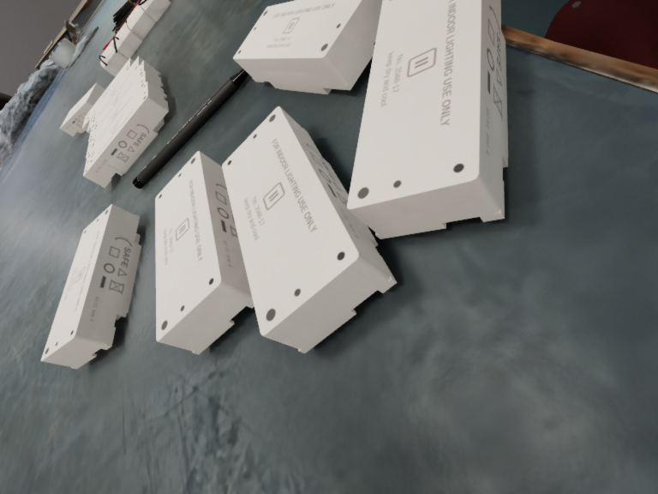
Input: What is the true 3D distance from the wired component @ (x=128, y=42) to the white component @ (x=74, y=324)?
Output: approximately 21.7in
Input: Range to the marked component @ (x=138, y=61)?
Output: approximately 16.2in
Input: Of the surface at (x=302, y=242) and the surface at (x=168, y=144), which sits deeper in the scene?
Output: the surface at (x=168, y=144)
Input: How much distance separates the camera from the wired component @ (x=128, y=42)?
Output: approximately 23.2in
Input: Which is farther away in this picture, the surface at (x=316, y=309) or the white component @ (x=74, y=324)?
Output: the white component @ (x=74, y=324)
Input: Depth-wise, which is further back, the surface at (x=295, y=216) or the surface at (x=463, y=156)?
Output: the surface at (x=295, y=216)
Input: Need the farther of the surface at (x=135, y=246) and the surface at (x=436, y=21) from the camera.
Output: the surface at (x=135, y=246)
